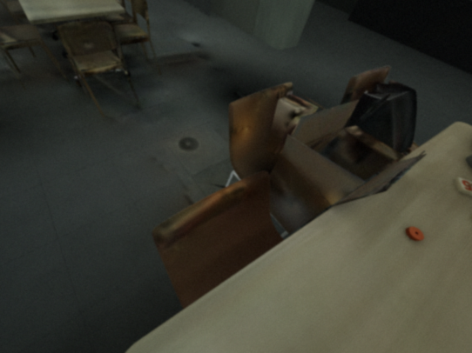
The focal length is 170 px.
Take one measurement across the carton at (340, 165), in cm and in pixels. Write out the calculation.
True size ≈ 27.2 cm
Edge pixels: (316, 112), (355, 199)
Apparent size = √((355 − 316)² + (199 − 112)²) = 95 px
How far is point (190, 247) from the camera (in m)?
0.498
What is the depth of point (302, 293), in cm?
35.1
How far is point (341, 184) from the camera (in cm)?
40.3
